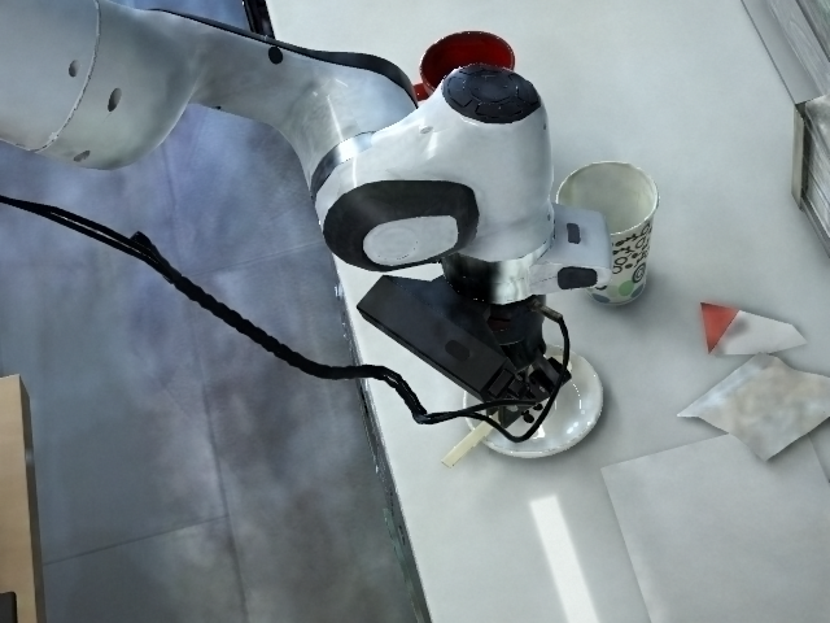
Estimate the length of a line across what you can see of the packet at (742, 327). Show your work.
True size: about 7.6 cm
Opposite edges: (705, 329), (793, 326)
Size in pixels = sqrt((793 - 705)^2 + (329 - 326)^2) = 88 px
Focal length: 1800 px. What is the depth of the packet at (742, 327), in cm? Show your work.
Depth = focal length * true size / size in pixels = 1800 * 7.6 / 88 = 155.5 cm
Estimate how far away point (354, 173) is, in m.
1.266
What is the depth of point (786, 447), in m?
1.496
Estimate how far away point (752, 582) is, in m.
1.420
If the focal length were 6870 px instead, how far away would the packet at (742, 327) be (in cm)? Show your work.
Depth = focal length * true size / size in pixels = 6870 * 7.6 / 88 = 593.3 cm
